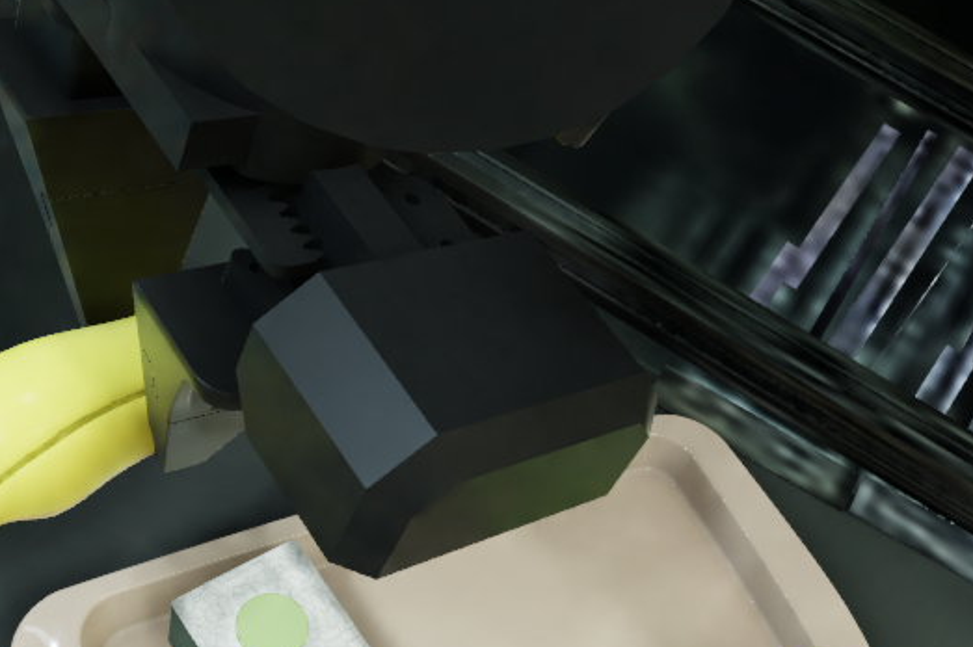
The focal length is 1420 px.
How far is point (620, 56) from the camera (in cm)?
13.6
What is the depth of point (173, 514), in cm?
39.3
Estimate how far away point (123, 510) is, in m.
0.391
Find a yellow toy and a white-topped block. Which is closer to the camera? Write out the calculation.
Yellow toy: pixel (21, 458), depth ≈ 27.8 cm
White-topped block: pixel (272, 614), depth ≈ 35.5 cm
Compare the depths: 27.8 < 35.5
Closer to the camera: yellow toy
